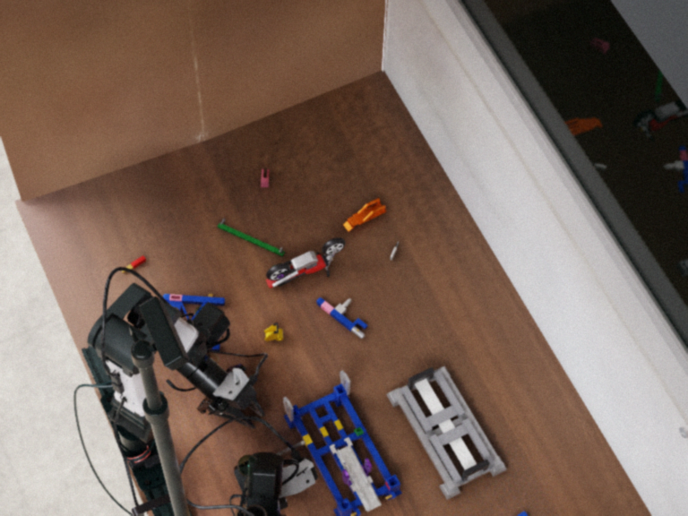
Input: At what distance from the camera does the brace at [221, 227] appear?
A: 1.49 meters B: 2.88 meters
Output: B: 2.88 meters
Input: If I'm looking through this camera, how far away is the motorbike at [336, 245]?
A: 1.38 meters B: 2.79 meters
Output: B: 2.79 meters
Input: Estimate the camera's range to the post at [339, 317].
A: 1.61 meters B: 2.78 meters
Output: B: 2.78 meters
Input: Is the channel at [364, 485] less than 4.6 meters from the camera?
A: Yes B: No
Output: A: Yes
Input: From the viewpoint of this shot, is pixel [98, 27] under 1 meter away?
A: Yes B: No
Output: B: No
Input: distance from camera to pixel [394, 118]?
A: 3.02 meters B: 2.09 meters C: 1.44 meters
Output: A: 3.02 meters
